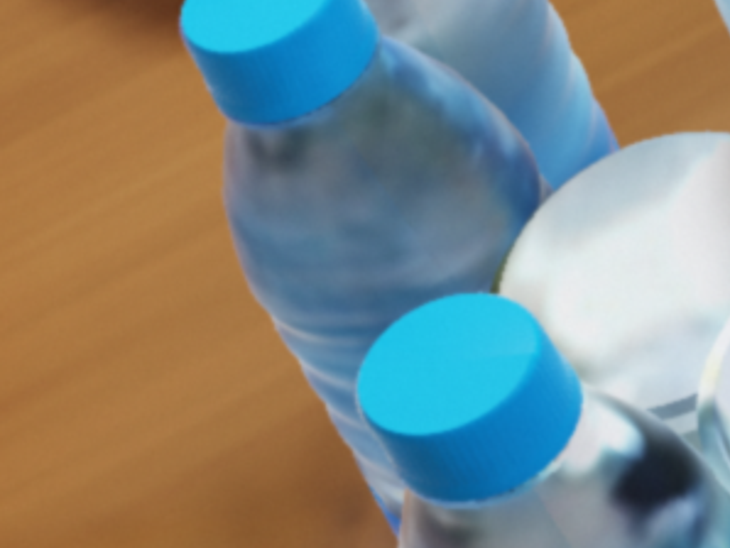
the spot at (540, 431) depth value (centimeters): 52
the spot at (376, 77) or the spot at (128, 478) in front: spot at (376, 77)
the spot at (297, 475) distance from lens (centimeters): 77
true distance the spot at (376, 77) to the spot at (540, 431) (centimeters): 11
more remote of the spot at (388, 248) and the spot at (177, 351): spot at (177, 351)
the spot at (15, 492) depth value (centimeters): 80
spatial distance the spot at (15, 492) to the spot at (297, 475) (centimeters): 7
